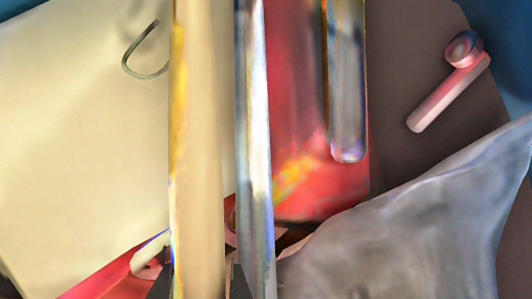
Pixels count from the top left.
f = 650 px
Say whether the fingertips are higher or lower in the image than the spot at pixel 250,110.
Lower
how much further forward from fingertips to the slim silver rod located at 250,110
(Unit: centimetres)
4.3 centimeters
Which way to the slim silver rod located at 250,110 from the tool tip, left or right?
Right
